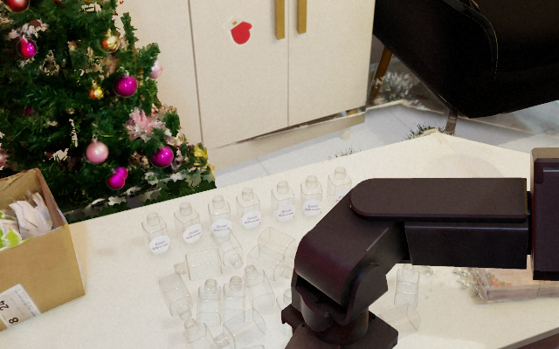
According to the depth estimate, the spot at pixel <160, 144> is 118.8 cm from the camera.
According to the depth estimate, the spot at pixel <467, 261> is 60.1 cm from the camera.
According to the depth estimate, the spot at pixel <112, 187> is 114.3 cm from the camera.
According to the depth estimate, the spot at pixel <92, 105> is 113.3 cm from the camera.
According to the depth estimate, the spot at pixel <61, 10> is 107.4 cm from the camera.
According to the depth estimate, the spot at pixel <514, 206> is 55.7 cm from the camera.
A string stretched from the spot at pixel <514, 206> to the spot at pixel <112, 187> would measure 75.5 cm.
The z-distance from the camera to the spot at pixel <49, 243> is 76.3 cm.
